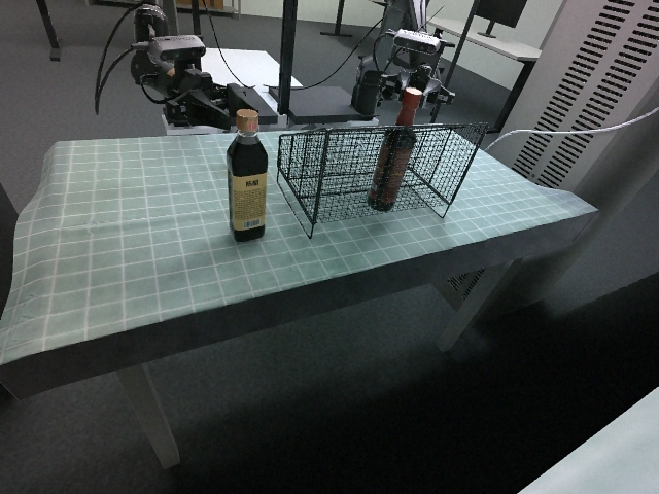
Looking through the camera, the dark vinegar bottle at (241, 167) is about 556 millimeters away.
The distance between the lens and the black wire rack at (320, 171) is 594 millimeters.
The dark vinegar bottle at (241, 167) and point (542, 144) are 1058 millimeters apart.
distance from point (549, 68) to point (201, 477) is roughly 1620 millimeters
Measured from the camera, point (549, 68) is 1073 millimeters away.
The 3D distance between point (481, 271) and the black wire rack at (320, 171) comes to 1110 millimeters.
